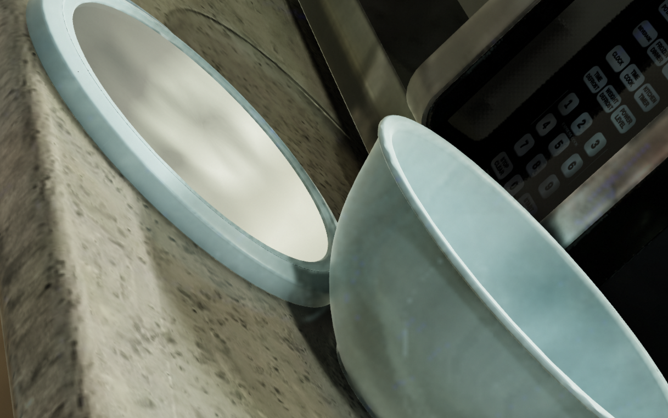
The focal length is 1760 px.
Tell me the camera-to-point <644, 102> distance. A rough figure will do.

It's about 82 centimeters away.

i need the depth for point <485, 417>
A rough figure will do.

Its depth is about 65 centimeters.

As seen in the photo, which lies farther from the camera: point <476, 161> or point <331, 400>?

Point <476, 161> is farther.

